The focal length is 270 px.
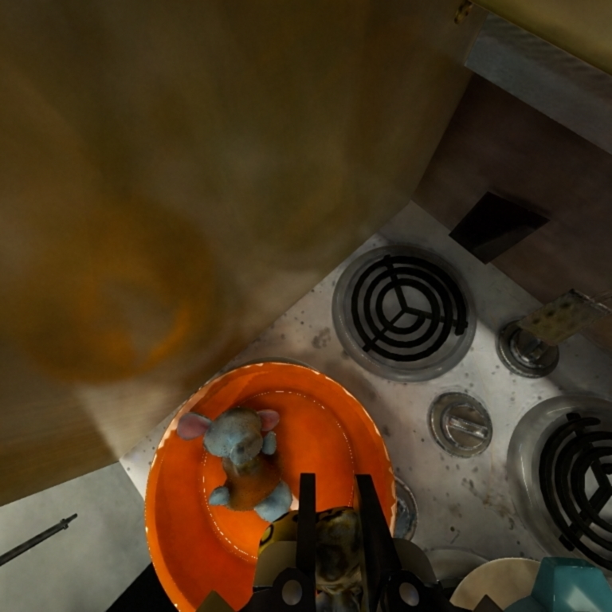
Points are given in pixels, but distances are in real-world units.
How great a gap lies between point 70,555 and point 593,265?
3.819 feet

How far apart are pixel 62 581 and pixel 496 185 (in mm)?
1188

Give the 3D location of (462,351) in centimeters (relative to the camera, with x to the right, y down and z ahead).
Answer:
(13.9, 4.0, 24.3)

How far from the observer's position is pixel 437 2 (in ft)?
0.35

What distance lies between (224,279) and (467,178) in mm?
221

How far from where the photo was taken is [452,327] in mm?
254

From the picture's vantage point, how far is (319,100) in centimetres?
10.0

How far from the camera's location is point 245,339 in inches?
9.54

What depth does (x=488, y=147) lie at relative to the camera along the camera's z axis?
0.666ft

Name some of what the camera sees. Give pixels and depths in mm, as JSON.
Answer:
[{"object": "hob knob", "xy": [455, 421], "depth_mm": 221}]

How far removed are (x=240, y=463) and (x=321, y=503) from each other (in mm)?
84

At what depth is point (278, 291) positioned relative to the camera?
8.37 inches

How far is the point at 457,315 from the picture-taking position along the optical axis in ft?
0.82

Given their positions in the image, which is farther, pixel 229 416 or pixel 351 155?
pixel 229 416

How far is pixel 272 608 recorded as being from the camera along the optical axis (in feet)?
0.22

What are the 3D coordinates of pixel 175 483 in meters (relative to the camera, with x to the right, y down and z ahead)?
(-0.091, 0.124, 0.193)

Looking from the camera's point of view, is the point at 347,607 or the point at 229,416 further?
the point at 229,416

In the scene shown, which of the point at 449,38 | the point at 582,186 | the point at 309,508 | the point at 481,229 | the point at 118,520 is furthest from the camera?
the point at 118,520
